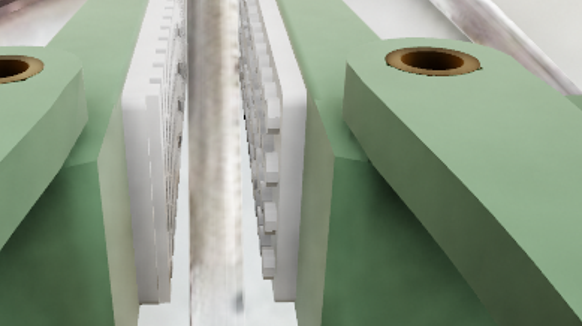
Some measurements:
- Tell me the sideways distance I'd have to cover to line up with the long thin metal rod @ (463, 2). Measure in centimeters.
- right by 6.0 centimeters
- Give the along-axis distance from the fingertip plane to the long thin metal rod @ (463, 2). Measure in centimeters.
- 5.2 centimeters
